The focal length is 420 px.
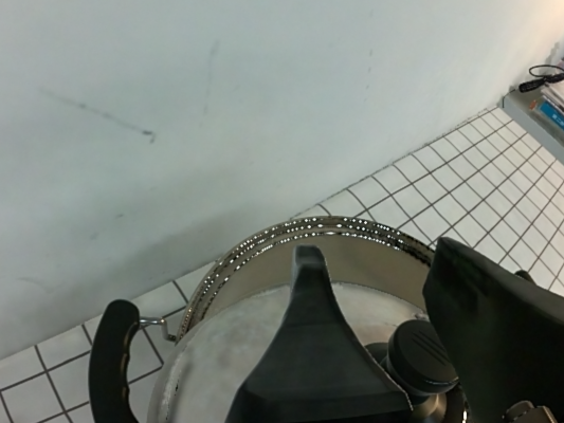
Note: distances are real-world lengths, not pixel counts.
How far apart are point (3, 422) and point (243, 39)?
34.4 centimetres

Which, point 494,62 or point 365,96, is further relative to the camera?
point 494,62

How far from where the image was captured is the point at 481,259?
0.336ft

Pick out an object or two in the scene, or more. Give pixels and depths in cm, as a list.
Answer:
- black bundled cable [549,79]: 74.2 cm

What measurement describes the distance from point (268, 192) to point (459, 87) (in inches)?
13.72

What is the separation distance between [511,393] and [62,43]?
0.20 metres

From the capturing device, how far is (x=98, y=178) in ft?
0.75

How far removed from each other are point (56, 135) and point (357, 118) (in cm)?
28.5

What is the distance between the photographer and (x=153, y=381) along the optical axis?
12.55 inches

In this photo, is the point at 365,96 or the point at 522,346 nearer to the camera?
the point at 522,346

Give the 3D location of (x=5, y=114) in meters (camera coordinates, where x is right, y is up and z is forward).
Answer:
(-0.124, 0.043, 0.156)

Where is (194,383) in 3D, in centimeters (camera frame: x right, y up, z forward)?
(-3.7, -7.6, 16.9)

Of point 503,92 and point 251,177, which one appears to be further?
point 503,92

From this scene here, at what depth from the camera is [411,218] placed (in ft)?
1.64

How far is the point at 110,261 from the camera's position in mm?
298

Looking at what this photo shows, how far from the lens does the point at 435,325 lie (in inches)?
4.60

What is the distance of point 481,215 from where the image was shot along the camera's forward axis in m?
0.54

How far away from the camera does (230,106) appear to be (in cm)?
26.0
